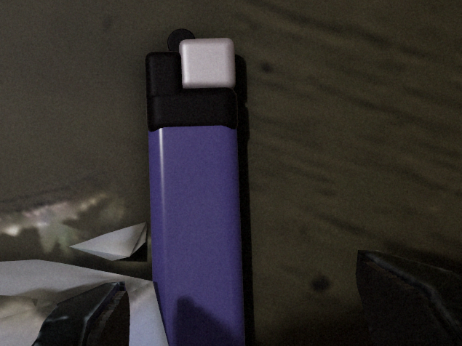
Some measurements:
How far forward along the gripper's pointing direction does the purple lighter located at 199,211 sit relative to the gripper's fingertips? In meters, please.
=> 0.032m in the pointing direction.
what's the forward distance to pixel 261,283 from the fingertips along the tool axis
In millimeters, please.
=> About 35mm along the axis.
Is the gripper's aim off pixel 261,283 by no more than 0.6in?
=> no
